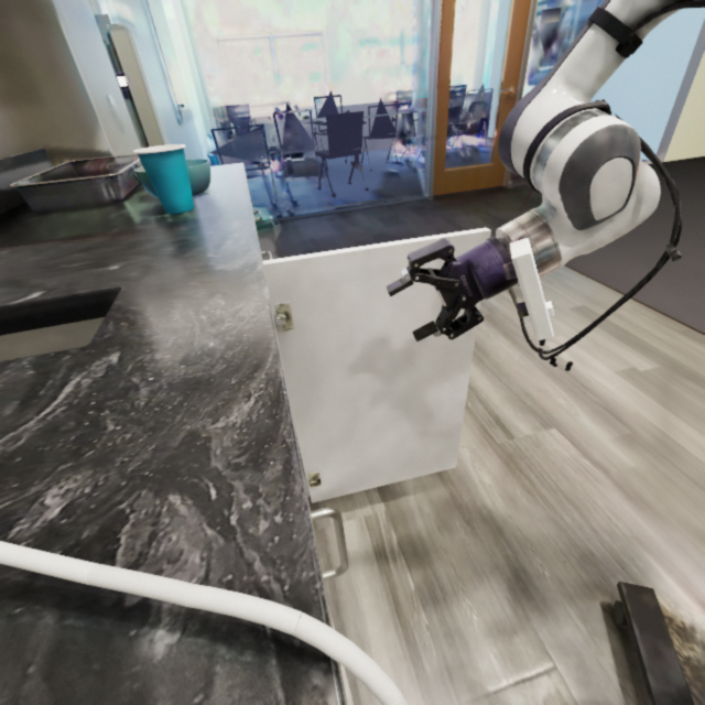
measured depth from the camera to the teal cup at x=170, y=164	0.72 m
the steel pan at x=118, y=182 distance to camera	0.91 m
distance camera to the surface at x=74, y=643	0.16 m
